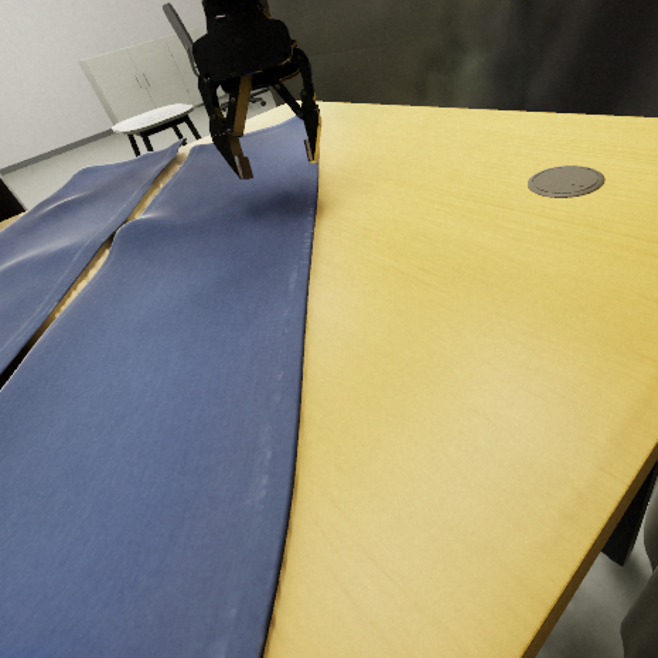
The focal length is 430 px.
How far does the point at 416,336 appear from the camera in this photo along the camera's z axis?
0.805 feet

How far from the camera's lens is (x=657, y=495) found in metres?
0.72

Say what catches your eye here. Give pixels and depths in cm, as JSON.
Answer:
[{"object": "white stool", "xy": [167, 116], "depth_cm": 153.1}]

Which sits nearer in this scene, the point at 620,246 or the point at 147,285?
the point at 620,246

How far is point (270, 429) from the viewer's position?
0.22m

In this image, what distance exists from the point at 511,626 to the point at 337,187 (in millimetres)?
390

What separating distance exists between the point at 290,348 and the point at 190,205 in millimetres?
310

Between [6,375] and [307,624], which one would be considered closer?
[307,624]

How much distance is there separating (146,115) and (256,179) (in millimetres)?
1490

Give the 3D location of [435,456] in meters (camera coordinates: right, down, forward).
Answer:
(0.047, 0.055, 0.189)

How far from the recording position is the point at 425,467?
187mm

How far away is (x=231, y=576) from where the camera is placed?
0.17 meters

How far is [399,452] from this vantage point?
19.6 cm

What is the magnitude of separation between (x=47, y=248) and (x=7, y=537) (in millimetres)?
368

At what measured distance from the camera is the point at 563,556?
0.15 metres

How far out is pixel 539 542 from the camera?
15.3cm

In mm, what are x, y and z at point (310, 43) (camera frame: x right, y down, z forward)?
(-56, -896, 1258)

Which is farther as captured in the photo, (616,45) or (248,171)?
(616,45)
